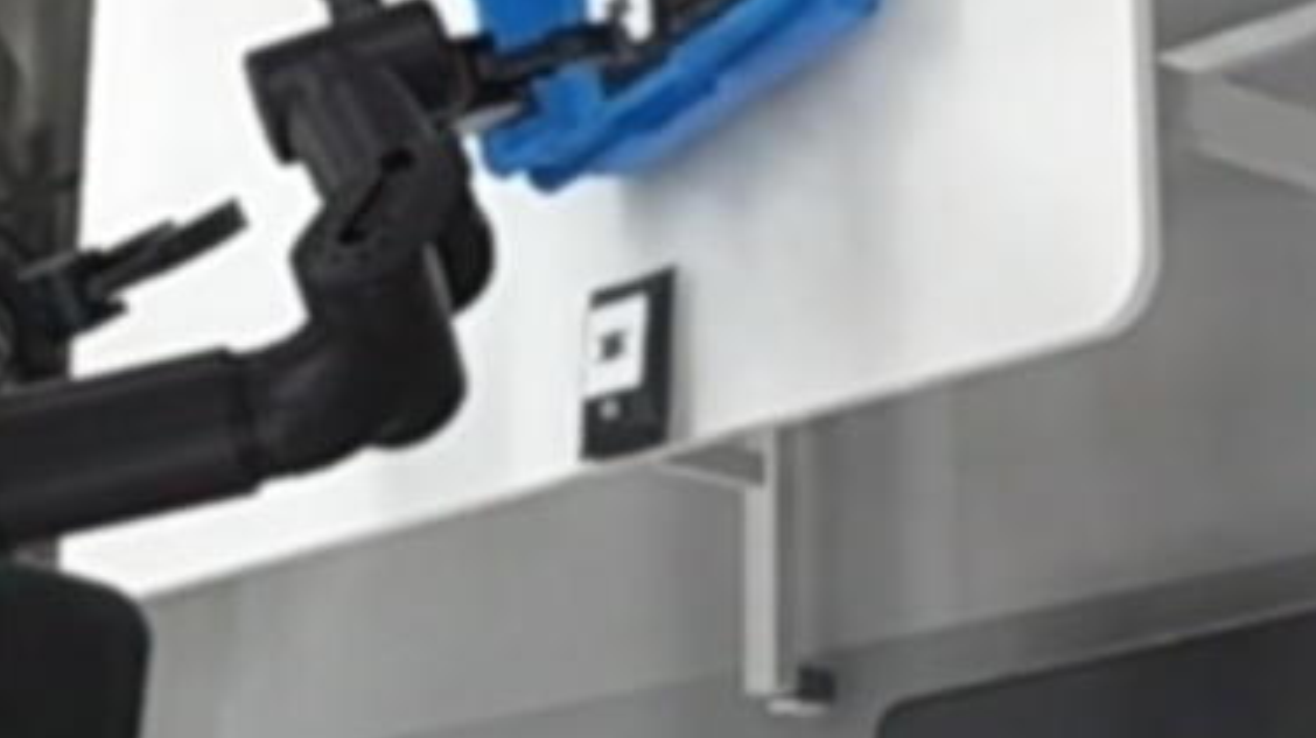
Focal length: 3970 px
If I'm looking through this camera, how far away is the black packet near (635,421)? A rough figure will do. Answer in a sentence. Its depth is about 2.7 m.
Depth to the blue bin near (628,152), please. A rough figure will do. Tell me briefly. 2.7 m from the camera.
